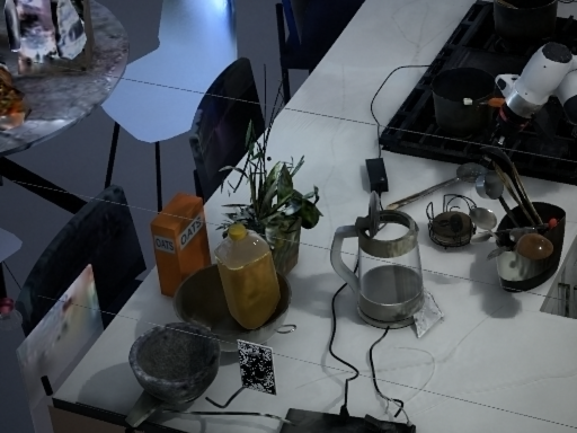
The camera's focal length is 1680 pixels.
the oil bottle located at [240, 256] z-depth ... 3.77m
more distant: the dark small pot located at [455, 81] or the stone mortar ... the dark small pot
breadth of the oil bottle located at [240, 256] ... 0.13m
